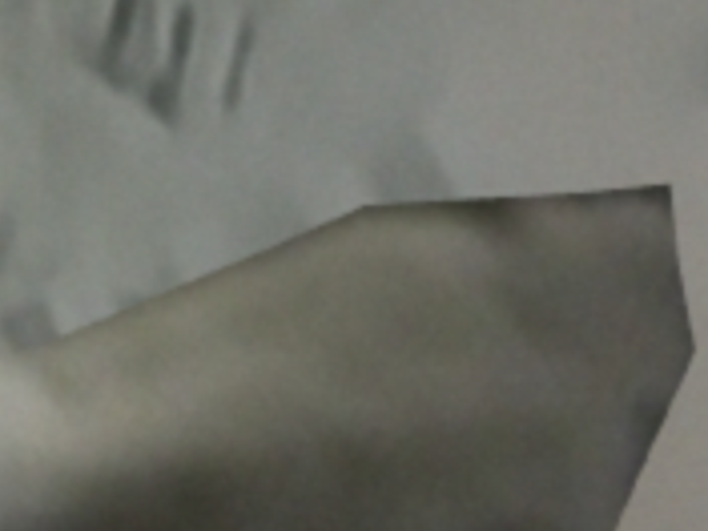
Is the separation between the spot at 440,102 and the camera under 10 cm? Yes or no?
no
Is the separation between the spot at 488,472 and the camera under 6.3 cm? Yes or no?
no
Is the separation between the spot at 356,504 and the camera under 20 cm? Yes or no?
yes
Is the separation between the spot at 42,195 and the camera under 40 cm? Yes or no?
yes
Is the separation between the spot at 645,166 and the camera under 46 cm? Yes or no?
yes
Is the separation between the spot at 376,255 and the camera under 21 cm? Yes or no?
yes
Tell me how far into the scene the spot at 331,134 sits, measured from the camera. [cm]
19.9 cm
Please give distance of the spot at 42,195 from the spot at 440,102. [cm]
8.0 cm
